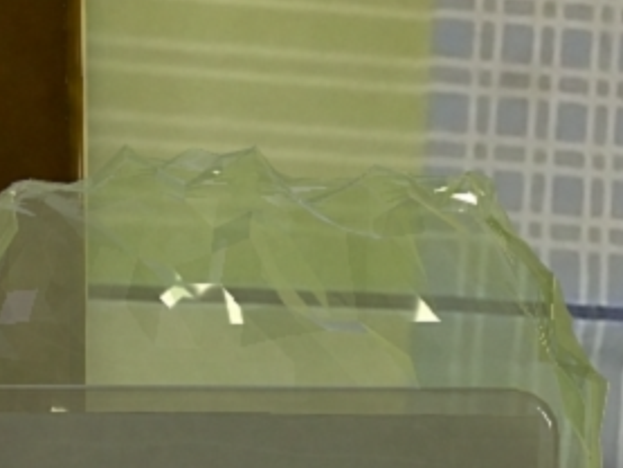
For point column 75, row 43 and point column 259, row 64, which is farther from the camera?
point column 259, row 64
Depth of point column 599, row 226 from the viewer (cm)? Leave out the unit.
36.3
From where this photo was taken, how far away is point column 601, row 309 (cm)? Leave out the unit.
36.3
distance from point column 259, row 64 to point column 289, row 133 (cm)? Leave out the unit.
1.7
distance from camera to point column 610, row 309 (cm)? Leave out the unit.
36.3
